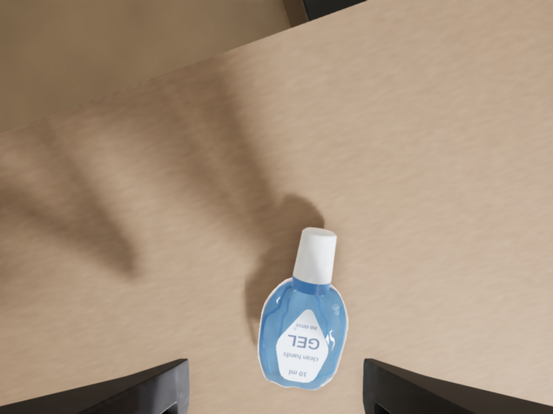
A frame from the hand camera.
**How far from the camera would you say the blue hand sanitizer bottle at pixel (308, 361) is?
a) 10.4 inches
b) 5.5 inches**
b

**I want to know how far the spot at (302, 333) is from the camera.
a) 5.5 inches
b) 18.3 inches
c) 8.2 inches
d) 12.3 inches**
a

**Could you figure out which of the spot at (291, 6) and the spot at (452, 393) is farther away?
a) the spot at (452, 393)
b) the spot at (291, 6)**
b

